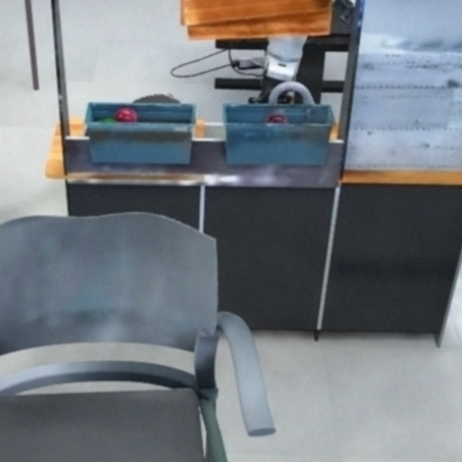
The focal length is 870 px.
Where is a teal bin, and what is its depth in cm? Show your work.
Position in the image: (315, 145)
Endpoints: (225, 133), (330, 134)
Size in pixels = sqrt((330 - 225)^2 + (134 - 133)^2) = 105 px
Physical size ≈ 24.3 cm
Depth = focal length * physical size / size in pixels = 870 * 24.3 / 105 = 201.3 cm
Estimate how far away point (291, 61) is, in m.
2.151
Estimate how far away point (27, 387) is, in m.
1.793
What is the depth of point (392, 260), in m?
2.276
